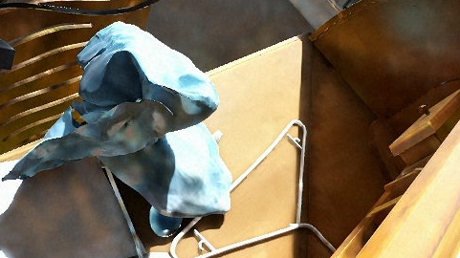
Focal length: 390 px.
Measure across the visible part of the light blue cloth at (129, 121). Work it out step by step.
Physical size ≈ 21.2 cm
Endpoints: (118, 178), (148, 33)
Size in the image = √((148 − 118)² + (178 − 33)²) = 148 px
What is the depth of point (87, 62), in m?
0.57
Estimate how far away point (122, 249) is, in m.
0.54
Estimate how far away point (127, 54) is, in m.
0.51
